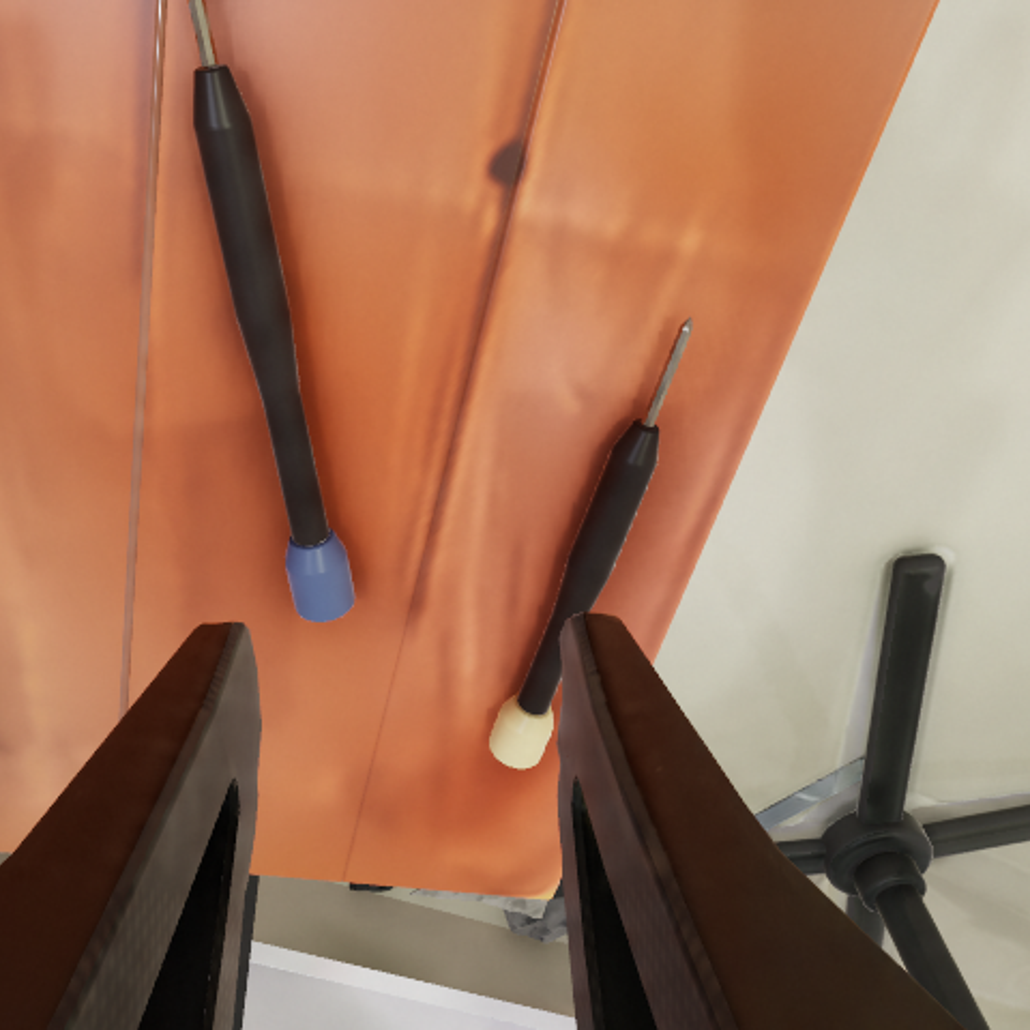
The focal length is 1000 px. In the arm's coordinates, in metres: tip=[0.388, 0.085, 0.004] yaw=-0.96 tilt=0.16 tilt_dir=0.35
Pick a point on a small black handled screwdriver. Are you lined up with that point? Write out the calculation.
Small black handled screwdriver: pixel (254, 271)
Spot straight below the gripper: (393, 302)
Gap right in the image ≈ -0.023 m
Gap up in the image ≈ 0.010 m
Image right, in the arm's axes = (cos(yaw), sin(yaw)) = (cos(-0.96), sin(-0.96)) = (0.574, -0.819)
Image up, in the arm's axes = (-sin(yaw), cos(yaw)) = (0.819, 0.574)
Move = gap right · image right + gap up · image up = -0.023 · (0.574, -0.819) + 0.010 · (0.819, 0.574) = (-0.005, 0.025) m
Goal = tip + move = (0.388, 0.085) + (-0.005, 0.025) = (0.383, 0.110) m
Length of the move = √((-0.005)² + 0.025²) = 0.025 m
Lined up (within 0.02 m)? 0.025 ≥ 0.02, so no
